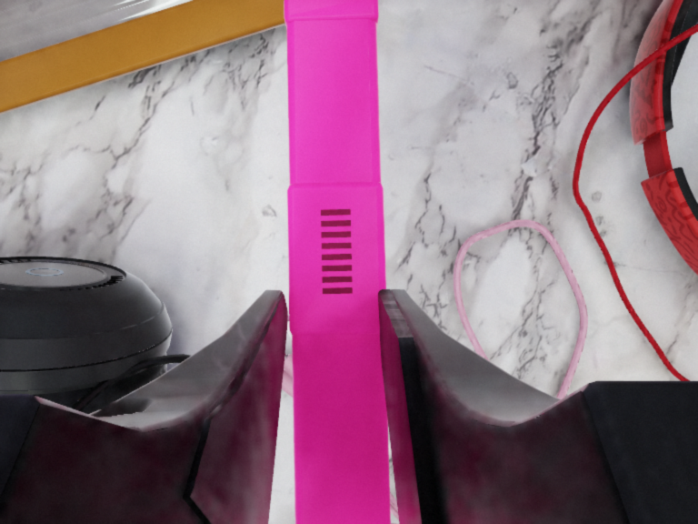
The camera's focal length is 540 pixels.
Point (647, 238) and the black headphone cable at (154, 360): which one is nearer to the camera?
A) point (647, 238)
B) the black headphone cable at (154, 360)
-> B
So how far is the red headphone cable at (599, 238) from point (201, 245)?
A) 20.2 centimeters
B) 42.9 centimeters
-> A
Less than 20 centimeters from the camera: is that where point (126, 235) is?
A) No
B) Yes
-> A
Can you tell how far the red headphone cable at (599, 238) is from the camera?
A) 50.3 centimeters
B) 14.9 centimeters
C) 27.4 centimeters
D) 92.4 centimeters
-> C
